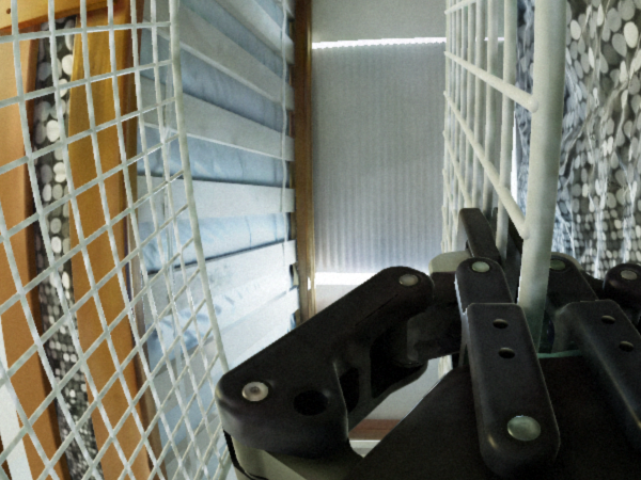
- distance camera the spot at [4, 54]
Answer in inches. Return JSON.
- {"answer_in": 26.4}
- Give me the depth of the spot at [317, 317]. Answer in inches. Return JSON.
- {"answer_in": 4.2}
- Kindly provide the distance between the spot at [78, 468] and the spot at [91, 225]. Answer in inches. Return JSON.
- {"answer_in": 15.1}
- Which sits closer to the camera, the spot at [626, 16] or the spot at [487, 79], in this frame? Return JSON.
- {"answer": "spot at [487, 79]"}
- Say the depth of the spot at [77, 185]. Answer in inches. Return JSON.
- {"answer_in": 25.6}
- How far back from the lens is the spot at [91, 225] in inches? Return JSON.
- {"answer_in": 25.5}
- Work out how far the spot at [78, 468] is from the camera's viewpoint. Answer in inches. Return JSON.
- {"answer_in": 27.9}
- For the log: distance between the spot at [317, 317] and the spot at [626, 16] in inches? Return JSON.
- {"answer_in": 23.5}
